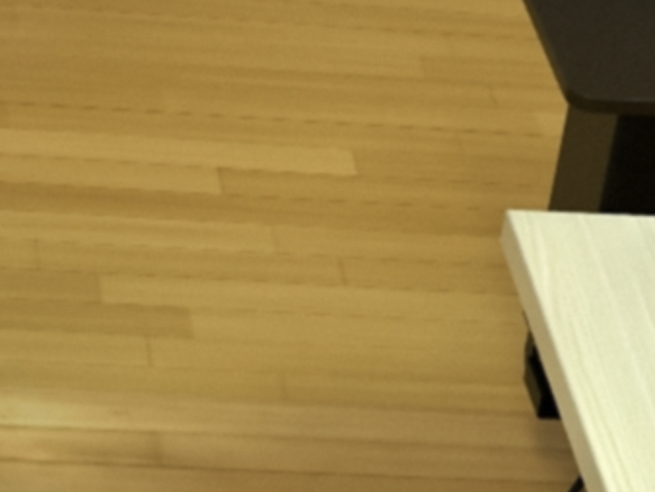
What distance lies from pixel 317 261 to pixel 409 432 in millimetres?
321

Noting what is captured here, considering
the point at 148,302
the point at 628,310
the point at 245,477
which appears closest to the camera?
the point at 628,310

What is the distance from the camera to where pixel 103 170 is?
413.2 cm

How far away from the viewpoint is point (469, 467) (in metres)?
3.731

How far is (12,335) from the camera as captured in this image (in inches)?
150.58

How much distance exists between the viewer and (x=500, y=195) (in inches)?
165.45

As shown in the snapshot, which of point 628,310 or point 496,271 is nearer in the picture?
point 628,310

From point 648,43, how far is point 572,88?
0.351 ft

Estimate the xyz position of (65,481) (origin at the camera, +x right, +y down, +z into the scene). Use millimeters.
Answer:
(-249, 223, 3618)

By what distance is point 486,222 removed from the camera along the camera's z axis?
4.147 meters

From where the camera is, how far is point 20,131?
164.57 inches

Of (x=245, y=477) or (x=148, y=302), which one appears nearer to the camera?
(x=245, y=477)

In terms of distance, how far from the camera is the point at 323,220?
410.3cm

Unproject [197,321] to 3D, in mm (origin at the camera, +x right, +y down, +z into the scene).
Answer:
(-133, 77, 3894)

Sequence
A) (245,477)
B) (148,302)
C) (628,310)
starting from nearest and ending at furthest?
(628,310) → (245,477) → (148,302)

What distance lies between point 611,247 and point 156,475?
3.345 ft

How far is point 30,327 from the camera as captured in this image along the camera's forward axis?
12.604ft

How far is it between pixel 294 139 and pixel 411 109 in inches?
6.56

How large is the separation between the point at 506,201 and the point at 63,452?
740 mm

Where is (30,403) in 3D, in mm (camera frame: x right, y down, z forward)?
(-290, 154, 3724)

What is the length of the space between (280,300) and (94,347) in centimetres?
22.8

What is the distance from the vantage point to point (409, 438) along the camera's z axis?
3761 millimetres
